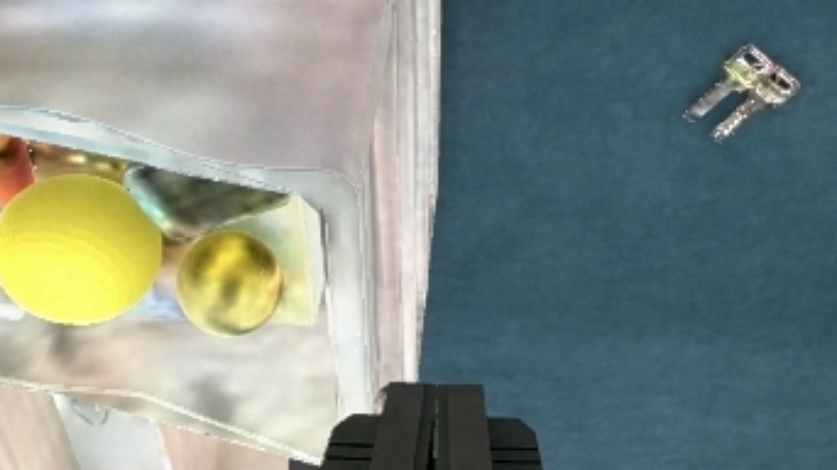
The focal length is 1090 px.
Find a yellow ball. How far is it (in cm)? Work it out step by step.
Pixel: (72, 263)
Edges: (19, 193), (132, 305)
Apparent size = √((132 - 19)² + (305 - 193)²) = 159 px
True size ≈ 3.1 cm
Depth = focal length × true size / apparent size = 1090 × 3.1 / 159 = 21.3 cm
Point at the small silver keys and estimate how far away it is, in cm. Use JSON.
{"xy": [764, 89], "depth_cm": 46.2}
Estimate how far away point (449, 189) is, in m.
0.503
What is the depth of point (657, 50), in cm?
45.4
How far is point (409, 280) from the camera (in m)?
0.356
